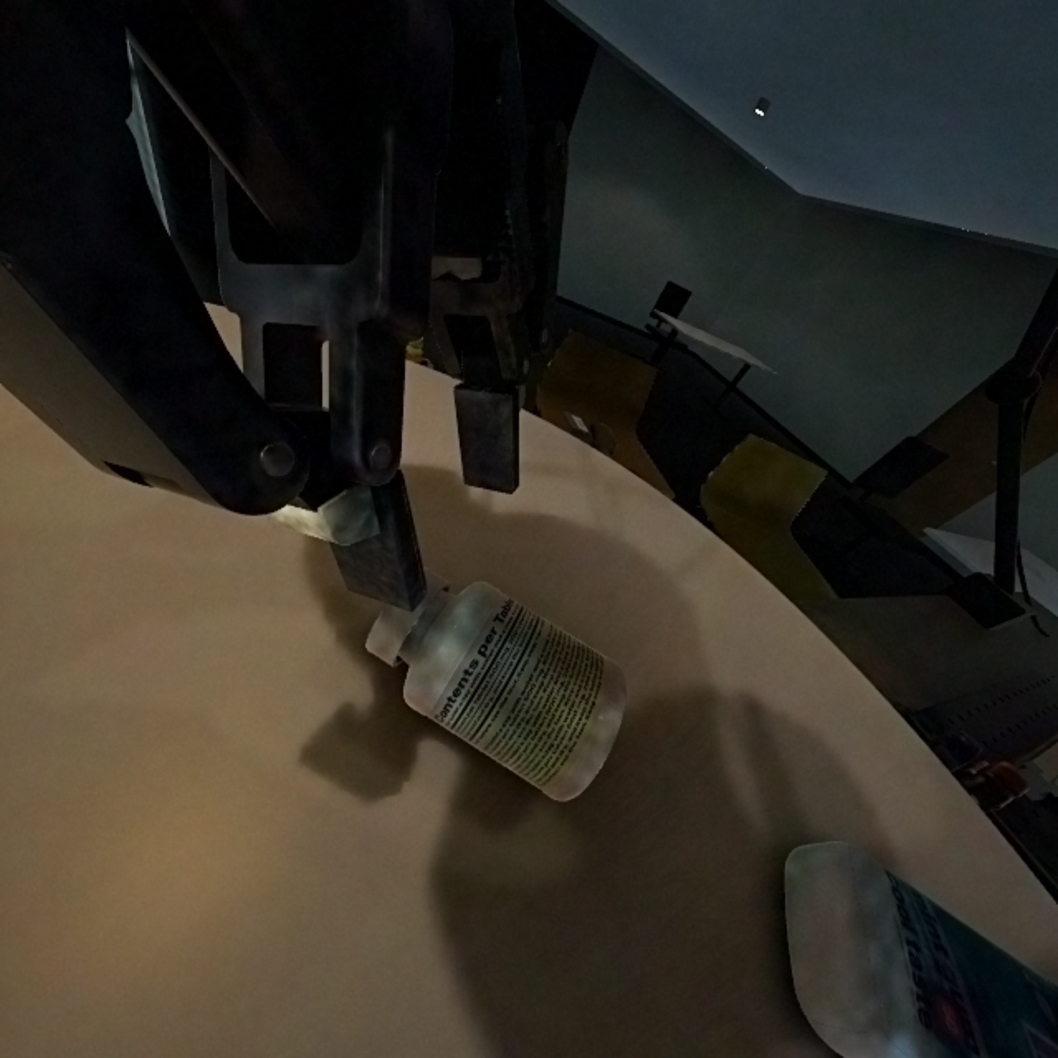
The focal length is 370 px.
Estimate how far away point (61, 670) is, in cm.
12.5
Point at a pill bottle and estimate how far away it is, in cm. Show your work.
Pixel: (501, 690)
Edges: (416, 622), (611, 747)
Size in pixels = √((611 - 416)² + (747 - 622)²) = 232 px
Physical size ≈ 8.1 cm
Distance = focal length · physical size / size in pixels = 370 · 8.1 / 232 = 12.9 cm
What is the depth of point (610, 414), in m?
1.342
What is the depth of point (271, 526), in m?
0.190
